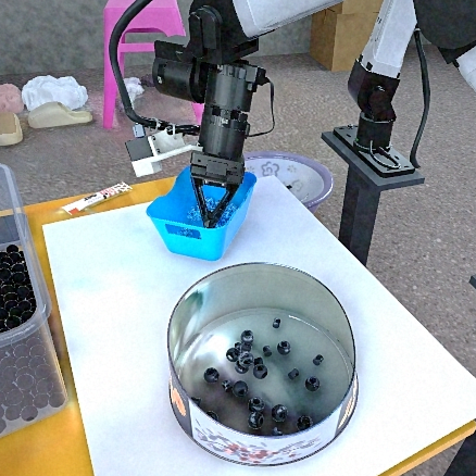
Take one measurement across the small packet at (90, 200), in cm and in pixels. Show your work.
Real size: about 10.8 cm
Endpoints: (66, 211), (128, 185)
Apparent size = sqrt((128 - 66)^2 + (211 - 185)^2) = 67 px
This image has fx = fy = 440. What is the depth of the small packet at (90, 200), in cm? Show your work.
Depth = focal length * real size / apparent size = 440 * 10.8 / 67 = 70.9 cm
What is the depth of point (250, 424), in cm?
39.8
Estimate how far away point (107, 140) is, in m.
1.882
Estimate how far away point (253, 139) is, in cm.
195.8
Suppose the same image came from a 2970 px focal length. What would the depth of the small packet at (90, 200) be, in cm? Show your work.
Depth = focal length * real size / apparent size = 2970 * 10.8 / 67 = 478.7 cm
